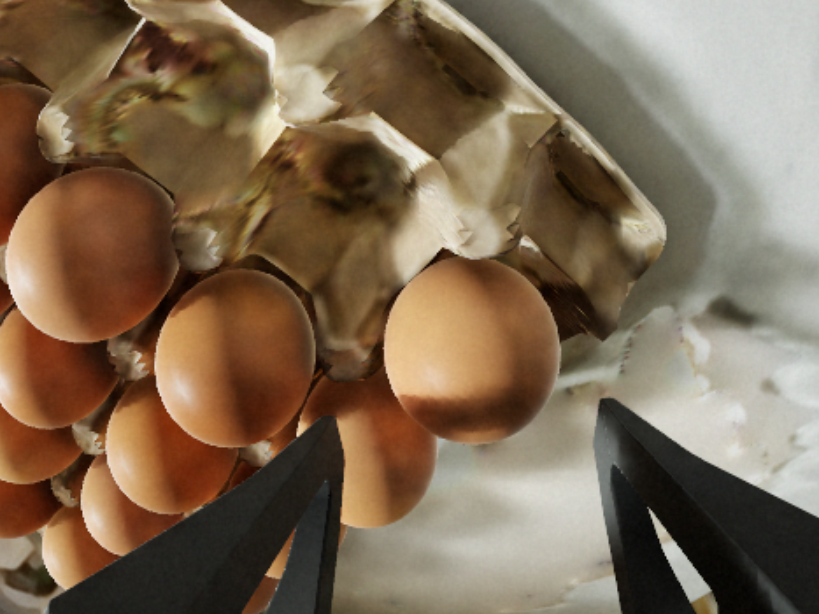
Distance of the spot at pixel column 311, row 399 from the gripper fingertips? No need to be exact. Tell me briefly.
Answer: About 6 cm straight-line.
